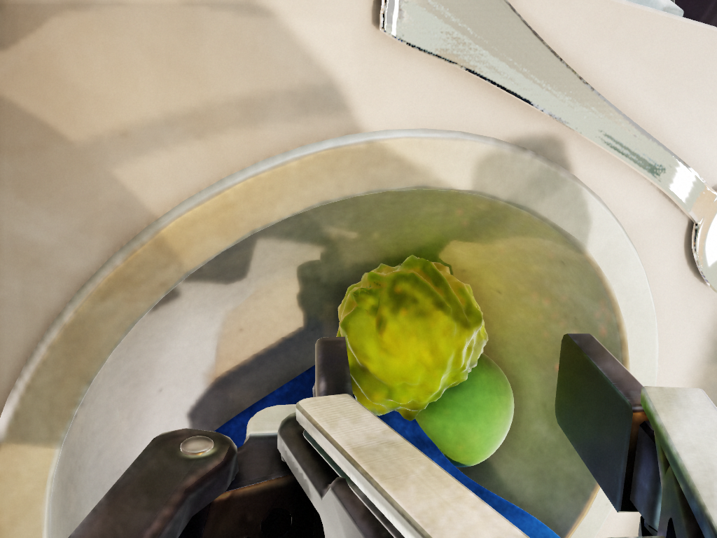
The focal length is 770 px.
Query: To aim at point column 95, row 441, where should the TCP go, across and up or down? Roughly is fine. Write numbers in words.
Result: Left eight centimetres and down two centimetres.
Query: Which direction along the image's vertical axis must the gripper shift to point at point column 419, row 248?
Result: Up.
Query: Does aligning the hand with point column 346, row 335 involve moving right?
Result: No.
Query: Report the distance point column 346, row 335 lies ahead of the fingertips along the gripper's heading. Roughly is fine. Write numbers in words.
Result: Three centimetres.
